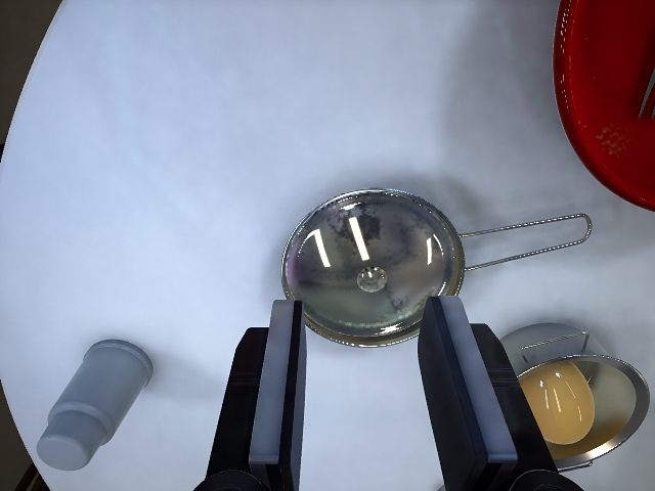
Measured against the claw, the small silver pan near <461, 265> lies right.
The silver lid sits 11.2 centimetres from the gripper's fingertips.
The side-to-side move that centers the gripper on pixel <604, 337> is 17.8 centimetres right.
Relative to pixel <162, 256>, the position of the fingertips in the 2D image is lower.
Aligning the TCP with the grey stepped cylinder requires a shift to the left.
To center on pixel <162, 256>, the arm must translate left.
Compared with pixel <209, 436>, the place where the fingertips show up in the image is higher.
